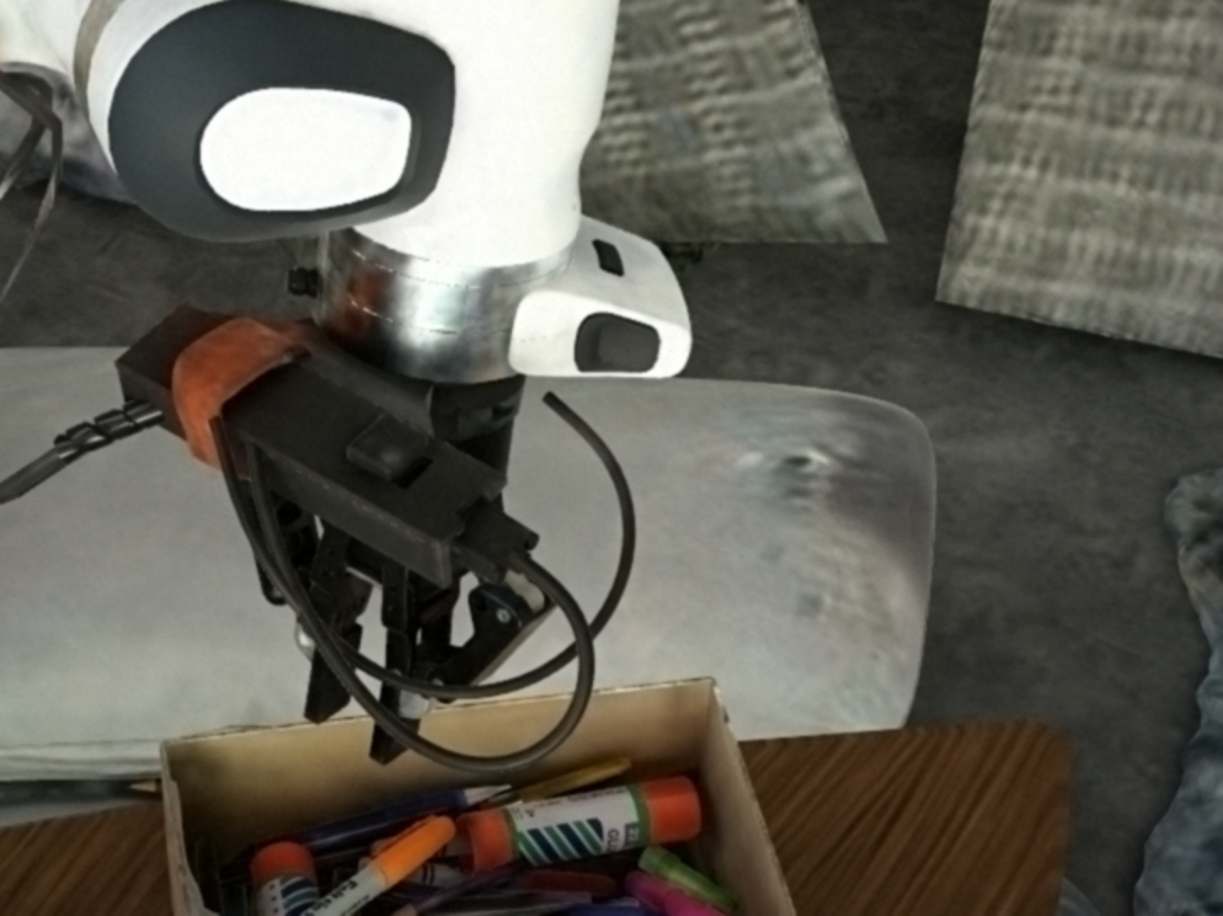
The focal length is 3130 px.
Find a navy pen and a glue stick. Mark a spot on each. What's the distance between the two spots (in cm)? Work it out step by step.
Navy pen: pixel (331, 829), depth ~ 130.6 cm
Glue stick: pixel (548, 829), depth ~ 129.3 cm
Gap across the image ~ 9.0 cm
Depth gap = 130.6 - 129.3 = 1.3 cm
Straight-line distance = sqrt(gap across the image**2 + depth gap**2) = sqrt(9.0**2 + 1.3**2) = 9.1 cm
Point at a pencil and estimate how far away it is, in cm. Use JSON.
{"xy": [600, 773], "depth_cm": 131.2}
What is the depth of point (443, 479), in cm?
101.8
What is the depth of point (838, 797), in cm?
139.5
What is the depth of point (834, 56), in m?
2.642
